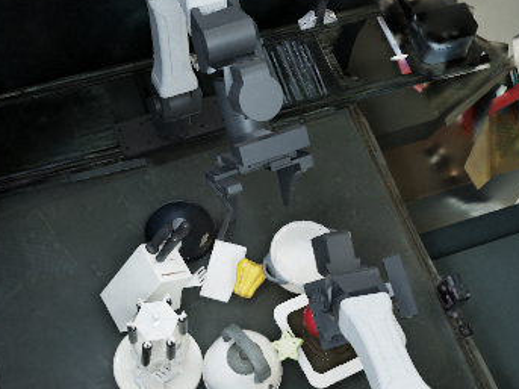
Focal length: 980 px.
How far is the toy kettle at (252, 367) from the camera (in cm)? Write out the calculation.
Real span ≈ 12.1 cm
Opposite edges: (203, 367), (281, 367)
Apparent span = 281 - 203 = 78 px
Depth = focal length × real span / apparent span = 980 × 12.1 / 78 = 152.0 cm
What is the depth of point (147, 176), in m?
1.706
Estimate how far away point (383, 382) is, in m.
1.148
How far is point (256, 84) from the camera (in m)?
1.187
